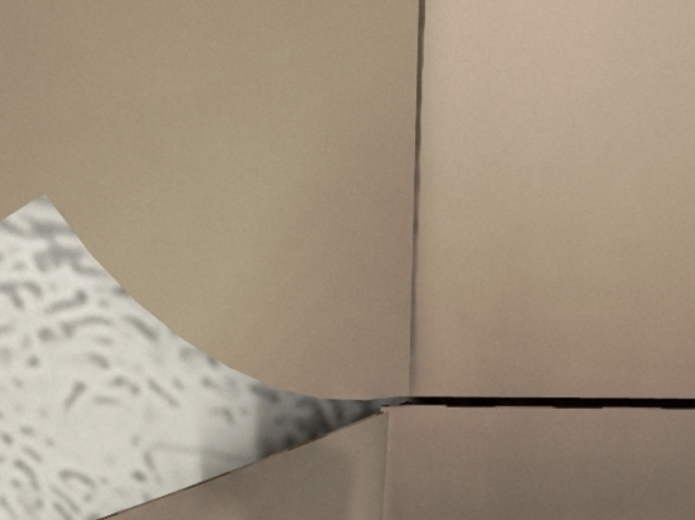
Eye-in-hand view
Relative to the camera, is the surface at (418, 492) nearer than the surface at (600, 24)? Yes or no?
No.
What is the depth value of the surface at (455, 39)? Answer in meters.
Around 0.096 m.
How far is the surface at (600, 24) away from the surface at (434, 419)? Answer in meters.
Around 0.052 m.
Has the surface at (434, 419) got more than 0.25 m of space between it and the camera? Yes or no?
No.
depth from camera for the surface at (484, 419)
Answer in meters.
Around 0.115 m.
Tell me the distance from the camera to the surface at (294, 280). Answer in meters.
Around 0.098 m.
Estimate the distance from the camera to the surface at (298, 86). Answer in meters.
Around 0.090 m.
